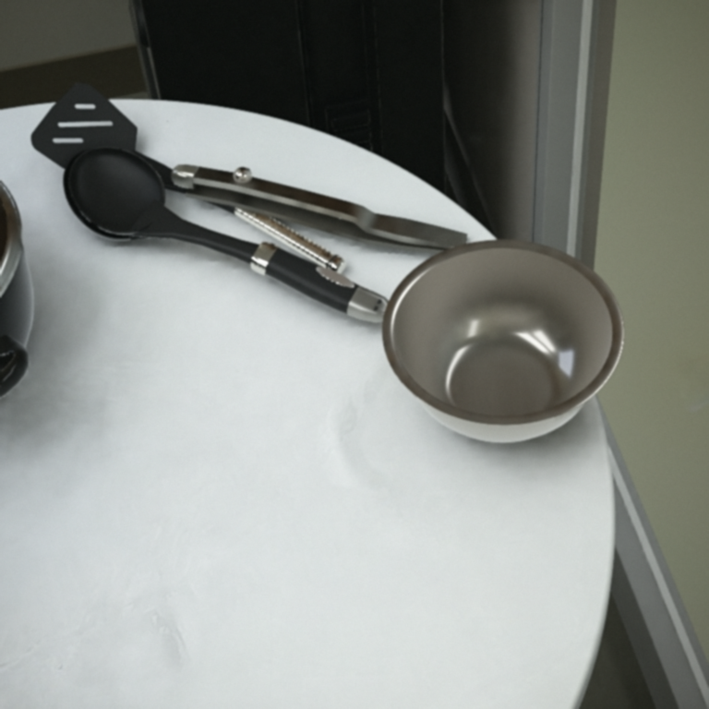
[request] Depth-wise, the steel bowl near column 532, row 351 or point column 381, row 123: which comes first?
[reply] The steel bowl near column 532, row 351.
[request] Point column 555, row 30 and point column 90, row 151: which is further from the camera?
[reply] Point column 555, row 30.
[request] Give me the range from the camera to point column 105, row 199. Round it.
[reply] 1.4 metres.
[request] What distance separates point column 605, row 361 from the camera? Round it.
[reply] 1.3 metres.
